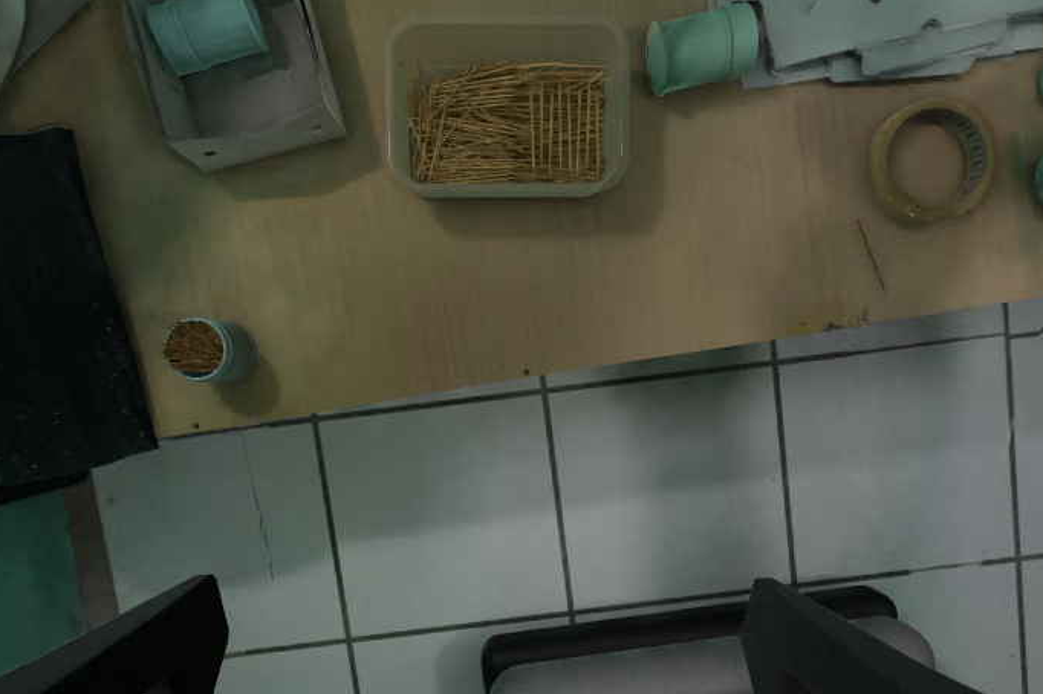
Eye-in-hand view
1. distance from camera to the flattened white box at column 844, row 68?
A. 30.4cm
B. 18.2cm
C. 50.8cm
C. 50.8cm
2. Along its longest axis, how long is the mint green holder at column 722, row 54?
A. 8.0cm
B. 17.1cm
A. 8.0cm
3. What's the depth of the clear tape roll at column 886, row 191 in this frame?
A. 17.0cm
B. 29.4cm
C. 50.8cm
C. 50.8cm
